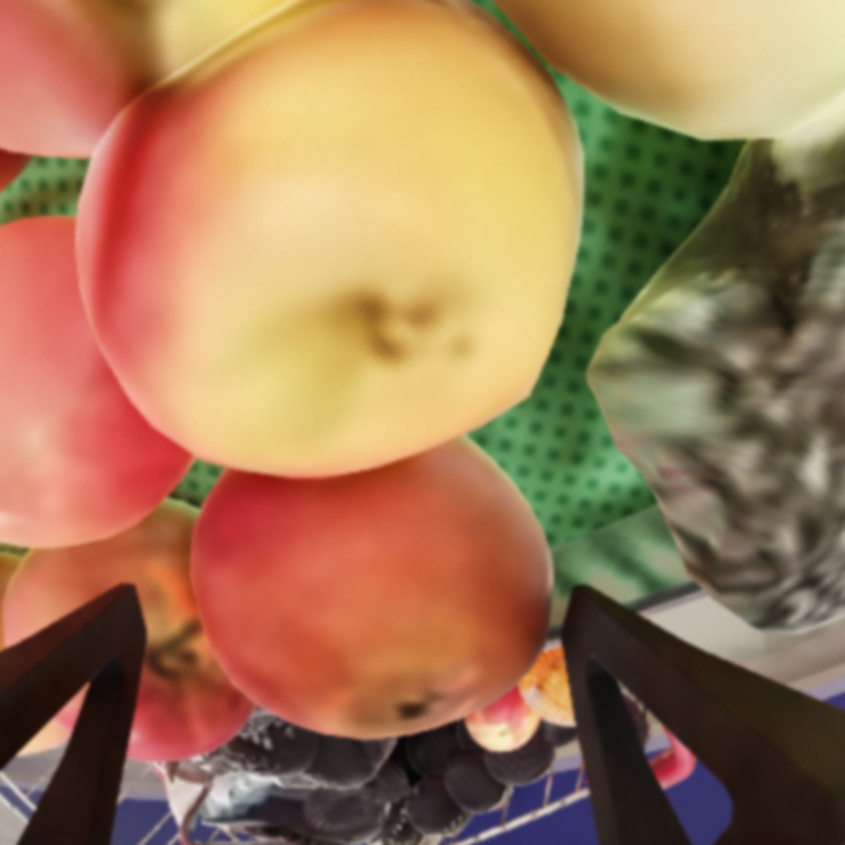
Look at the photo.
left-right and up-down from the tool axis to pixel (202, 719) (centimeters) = 3.8 to the left, then 4.2 down
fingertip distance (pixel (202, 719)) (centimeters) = 5.7
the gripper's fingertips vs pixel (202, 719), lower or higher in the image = higher
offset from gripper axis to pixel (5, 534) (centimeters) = 7.3 to the left, then 1.2 up
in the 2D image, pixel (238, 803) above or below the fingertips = below
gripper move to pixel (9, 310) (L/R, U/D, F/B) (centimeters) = 6.0 to the left, then 5.9 up, then 0.8 forward
